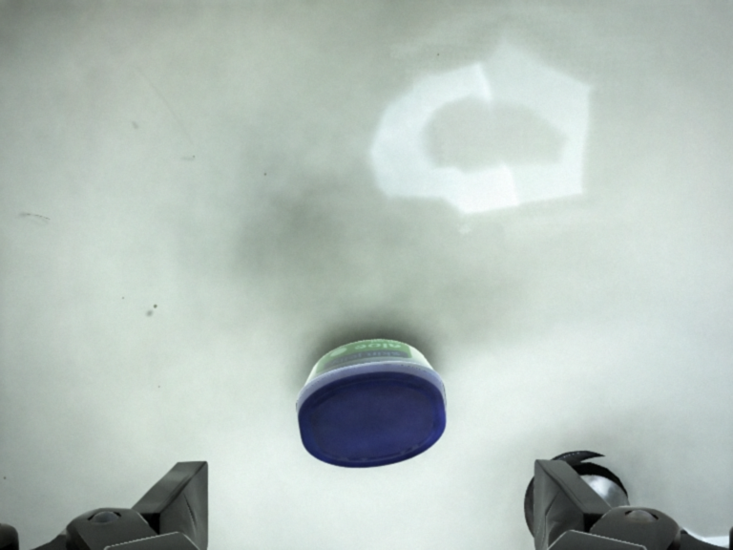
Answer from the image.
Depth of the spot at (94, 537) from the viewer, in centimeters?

10.4 centimeters

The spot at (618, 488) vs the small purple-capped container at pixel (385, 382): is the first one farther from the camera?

yes

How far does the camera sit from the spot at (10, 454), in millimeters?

238 millimeters

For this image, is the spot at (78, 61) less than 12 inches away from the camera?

yes

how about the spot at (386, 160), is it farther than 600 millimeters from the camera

no

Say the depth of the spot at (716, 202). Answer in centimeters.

27.2 centimeters

